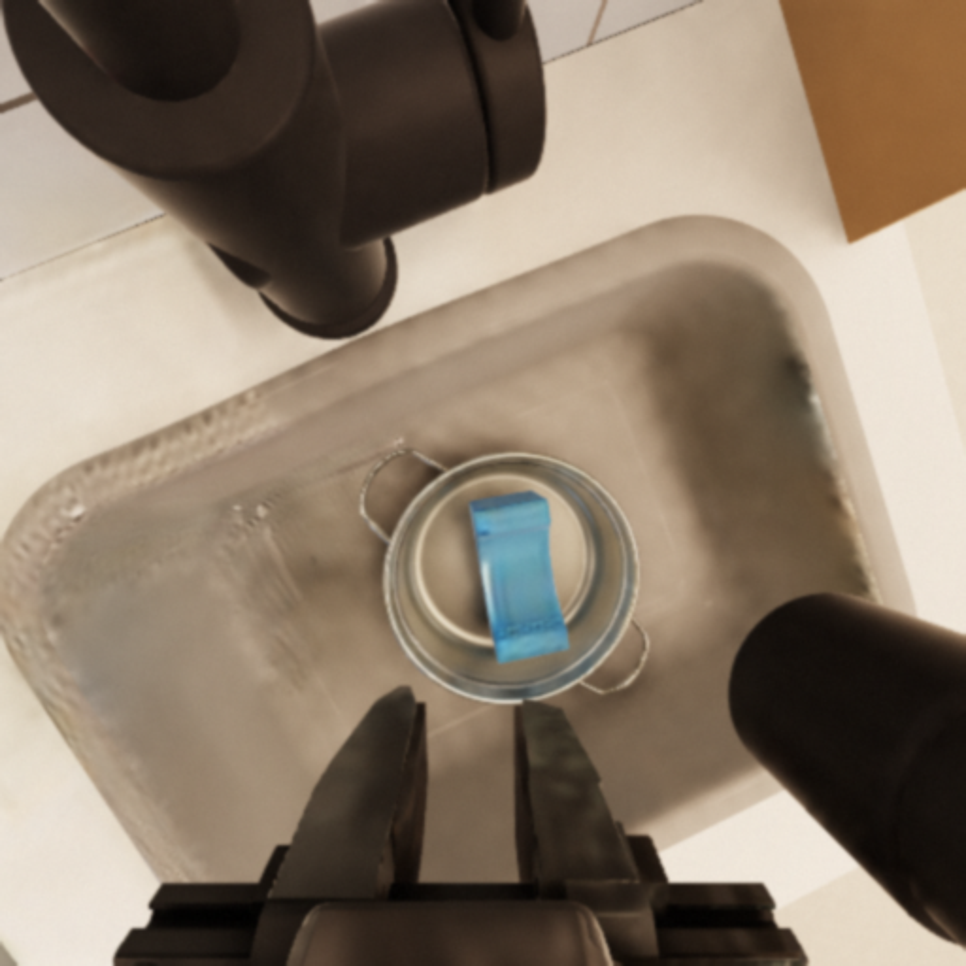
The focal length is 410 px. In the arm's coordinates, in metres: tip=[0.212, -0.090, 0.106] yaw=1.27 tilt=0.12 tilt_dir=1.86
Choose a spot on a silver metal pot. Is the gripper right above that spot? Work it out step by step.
Silver metal pot: at (434, 587)
Where the gripper would land: (458, 607)
Offset right in the picture: about -0.011 m
Offset up in the picture: about 0.010 m
Picture right, in the arm's axes = (cos(yaw), sin(yaw)) = (cos(1.27), sin(1.27)) = (0.296, 0.955)
Picture up, in the arm's axes = (-sin(yaw), cos(yaw)) = (-0.955, 0.296)
Move = offset right * picture right + offset up * picture up = -0.011 * (0.296, 0.955) + 0.010 * (-0.955, 0.296) = (-0.013, -0.008) m
New position = tip + move = (0.212, -0.090) + (-0.013, -0.008) = (0.199, -0.098) m
Distance to move = sqrt((-0.013)^2 + (-0.008)^2) = 0.015 m
Lined up (within 0.02 m)? 0.015 < 0.02, so yes
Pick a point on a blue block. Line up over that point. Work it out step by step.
Blue block: at (504, 521)
Where the gripper would land: (458, 607)
Offset right in the picture: about 0.016 m
Offset up in the picture: about 0.046 m
Picture right, in the arm's axes = (cos(yaw), sin(yaw)) = (cos(1.27), sin(1.27)) = (0.296, 0.955)
Picture up, in the arm's axes = (-sin(yaw), cos(yaw)) = (-0.955, 0.296)
Move = offset right * picture right + offset up * picture up = 0.016 * (0.296, 0.955) + 0.046 * (-0.955, 0.296) = (-0.039, 0.029) m
New position = tip + move = (0.212, -0.090) + (-0.039, 0.029) = (0.173, -0.061) m
Distance to move = sqrt((-0.039)^2 + 0.029^2) = 0.049 m
Lined up to begin with (within 0.02 m)? 0.049 >= 0.02, so no
